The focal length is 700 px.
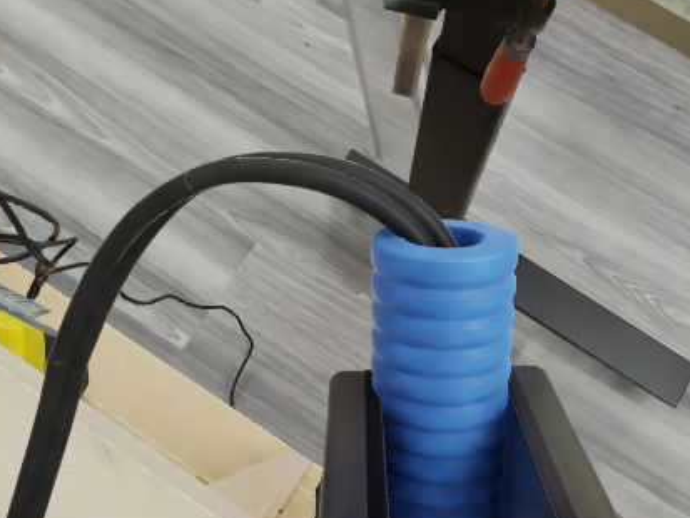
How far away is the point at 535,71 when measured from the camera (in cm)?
132.8

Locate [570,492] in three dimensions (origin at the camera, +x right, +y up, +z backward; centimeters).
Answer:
(2.1, -2.2, -6.5)

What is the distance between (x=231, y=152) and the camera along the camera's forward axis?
4.275ft

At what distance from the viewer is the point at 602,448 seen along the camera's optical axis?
1.17 m

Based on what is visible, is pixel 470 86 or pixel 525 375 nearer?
pixel 525 375

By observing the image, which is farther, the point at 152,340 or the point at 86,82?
the point at 86,82

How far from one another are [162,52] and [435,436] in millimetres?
1386

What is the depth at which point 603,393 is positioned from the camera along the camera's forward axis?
1.19m

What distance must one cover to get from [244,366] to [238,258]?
0.638ft

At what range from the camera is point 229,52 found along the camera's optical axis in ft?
4.43

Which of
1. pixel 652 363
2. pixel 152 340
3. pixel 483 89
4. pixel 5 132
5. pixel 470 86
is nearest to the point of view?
pixel 483 89

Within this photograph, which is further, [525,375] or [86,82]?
[86,82]

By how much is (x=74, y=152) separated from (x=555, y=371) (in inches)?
37.64

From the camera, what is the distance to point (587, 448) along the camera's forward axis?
1.17 meters

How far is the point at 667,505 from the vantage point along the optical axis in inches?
45.14

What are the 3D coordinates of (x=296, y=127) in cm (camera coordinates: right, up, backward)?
(-9.0, 24.4, -131.2)

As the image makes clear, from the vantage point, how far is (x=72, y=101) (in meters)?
1.33

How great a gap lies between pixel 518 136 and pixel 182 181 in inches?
50.51

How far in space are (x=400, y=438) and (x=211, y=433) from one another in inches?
40.37

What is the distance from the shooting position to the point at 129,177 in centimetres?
129.6

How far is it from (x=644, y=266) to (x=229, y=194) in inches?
29.78

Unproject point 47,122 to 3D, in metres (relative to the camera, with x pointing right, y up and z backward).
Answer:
(-0.556, 0.254, -1.324)

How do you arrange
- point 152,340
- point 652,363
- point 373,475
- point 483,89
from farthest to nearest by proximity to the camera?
point 152,340
point 652,363
point 483,89
point 373,475
